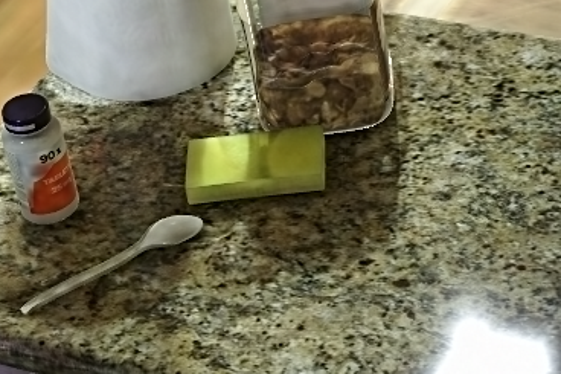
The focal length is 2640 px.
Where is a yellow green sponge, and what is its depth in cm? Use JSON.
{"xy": [299, 154], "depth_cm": 217.7}
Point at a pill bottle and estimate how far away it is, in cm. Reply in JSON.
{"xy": [48, 196], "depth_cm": 218.5}
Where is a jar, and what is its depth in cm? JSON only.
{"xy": [337, 58], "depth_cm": 217.8}
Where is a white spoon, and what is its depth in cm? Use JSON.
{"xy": [179, 228], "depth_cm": 214.5}
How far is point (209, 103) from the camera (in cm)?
230.3
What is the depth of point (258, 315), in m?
2.05
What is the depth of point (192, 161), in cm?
220.1
